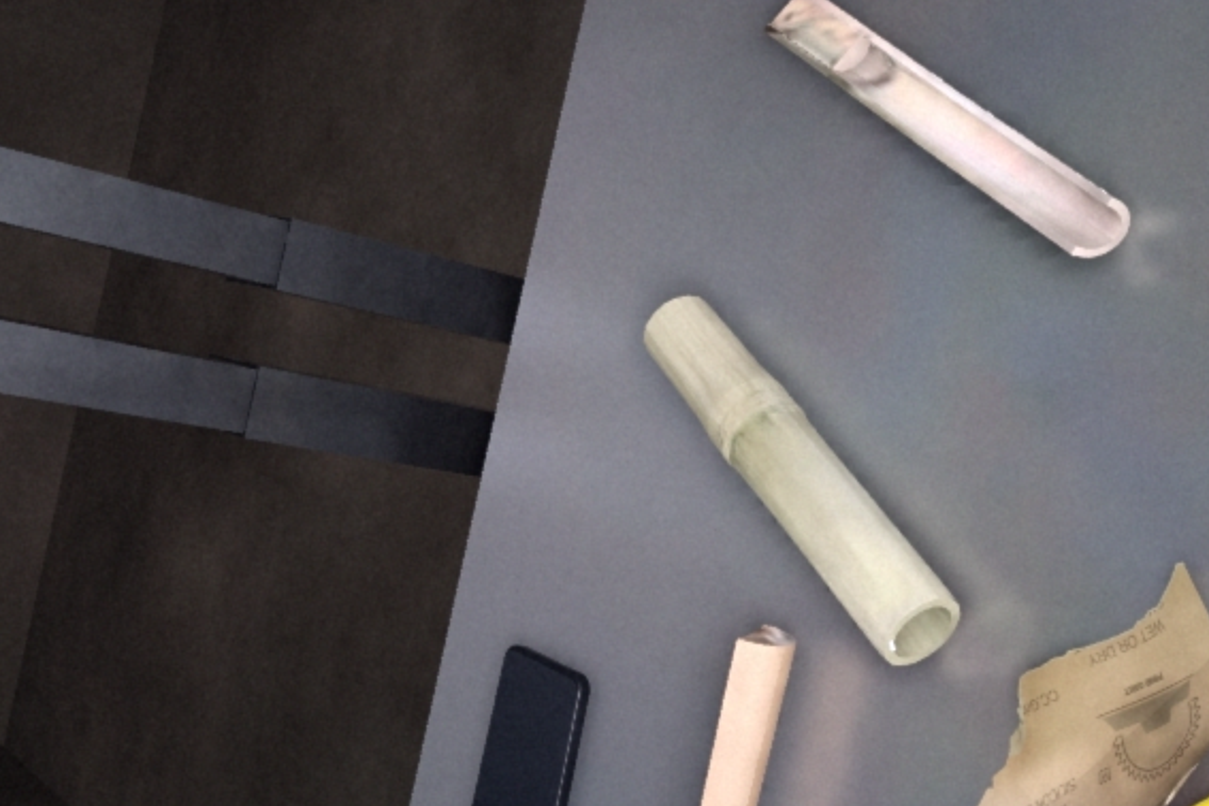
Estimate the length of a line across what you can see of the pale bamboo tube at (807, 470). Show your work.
True size ≈ 4.0 cm
Edges: (765, 504), (831, 452)
Size in pixels = √((831 - 765)² + (504 - 452)²) = 84 px
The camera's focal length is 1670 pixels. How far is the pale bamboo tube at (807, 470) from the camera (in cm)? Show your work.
Depth = focal length × true size / size in pixels = 1670 × 4.0 / 84 = 79.5 cm
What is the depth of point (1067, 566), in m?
0.708
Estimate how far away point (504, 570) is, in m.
1.015
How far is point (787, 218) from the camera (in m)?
0.875
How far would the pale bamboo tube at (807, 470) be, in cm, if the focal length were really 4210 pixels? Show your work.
Depth = focal length × true size / size in pixels = 4210 × 4.0 / 84 = 200.5 cm
